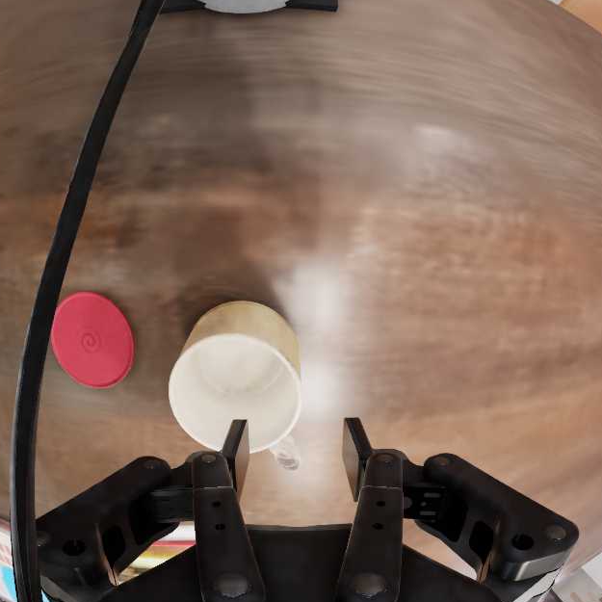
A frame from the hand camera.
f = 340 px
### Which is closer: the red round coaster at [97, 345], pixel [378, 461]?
Pixel [378, 461]

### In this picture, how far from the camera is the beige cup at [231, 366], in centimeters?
26.7 cm

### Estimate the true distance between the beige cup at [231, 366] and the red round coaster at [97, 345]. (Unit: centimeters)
12.1 cm

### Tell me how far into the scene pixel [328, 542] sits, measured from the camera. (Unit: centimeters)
6.6 cm

